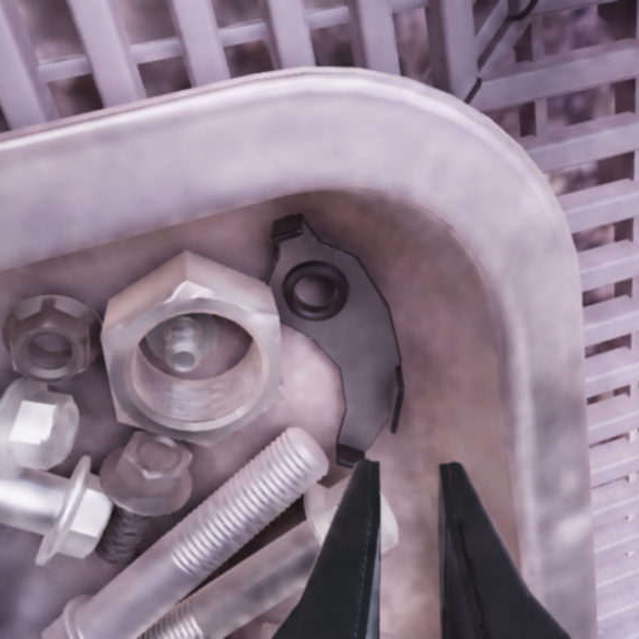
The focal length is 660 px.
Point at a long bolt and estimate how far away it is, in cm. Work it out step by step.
Pixel: (267, 476)
Opposite edges: (171, 530), (207, 575)
Size in pixels = √((207 - 171)² + (575 - 530)²) = 58 px
Real size ≈ 1.0 cm
Distance = focal length · real size / size in pixels = 660 · 1.0 / 58 = 11.4 cm
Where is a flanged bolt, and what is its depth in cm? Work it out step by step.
Pixel: (131, 472)
Opposite edges: (103, 462), (158, 516)
Size in pixels = √((158 - 103)² + (516 - 462)²) = 77 px
Real size ≈ 1.3 cm
Distance = focal length · real size / size in pixels = 660 · 1.3 / 77 = 11.1 cm
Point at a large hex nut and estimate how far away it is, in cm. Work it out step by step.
Pixel: (257, 391)
Opposite edges: (175, 257), (213, 444)
Size in pixels = √((213 - 175)² + (444 - 257)²) = 191 px
Real size ≈ 2.9 cm
Distance = focal length · real size / size in pixels = 660 · 2.9 / 191 = 10.0 cm
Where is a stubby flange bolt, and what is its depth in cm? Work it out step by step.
Pixel: (34, 417)
Opposite edges: (8, 387), (30, 468)
Size in pixels = √((30 - 8)² + (468 - 387)²) = 84 px
Real size ≈ 1.2 cm
Distance = focal length · real size / size in pixels = 660 · 1.2 / 84 = 9.4 cm
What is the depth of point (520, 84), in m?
0.109
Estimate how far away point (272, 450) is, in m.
0.115
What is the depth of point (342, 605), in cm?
6.2
